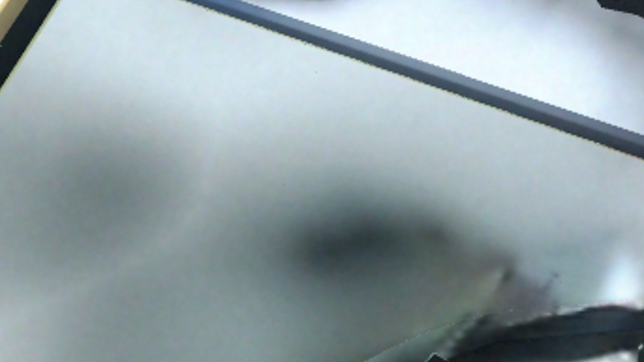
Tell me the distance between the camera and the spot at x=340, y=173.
~2.91 m
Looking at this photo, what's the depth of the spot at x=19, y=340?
~2.76 m
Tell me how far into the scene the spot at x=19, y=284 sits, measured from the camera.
~2.80 m
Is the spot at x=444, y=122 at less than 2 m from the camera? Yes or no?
No
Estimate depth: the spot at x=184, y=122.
~2.92 m
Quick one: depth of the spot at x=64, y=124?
~2.91 m
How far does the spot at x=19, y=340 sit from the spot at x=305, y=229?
~0.23 m
